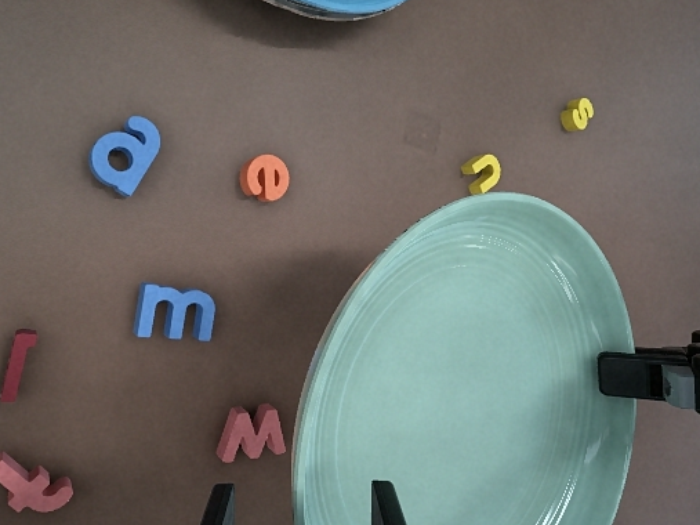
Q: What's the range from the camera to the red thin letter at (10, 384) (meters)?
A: 0.215 meters.
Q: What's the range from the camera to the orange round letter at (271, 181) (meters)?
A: 0.271 meters.
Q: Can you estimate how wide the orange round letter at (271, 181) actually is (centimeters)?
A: 2.6 centimeters.
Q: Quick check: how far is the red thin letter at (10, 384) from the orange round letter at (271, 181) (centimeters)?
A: 15.2 centimeters.
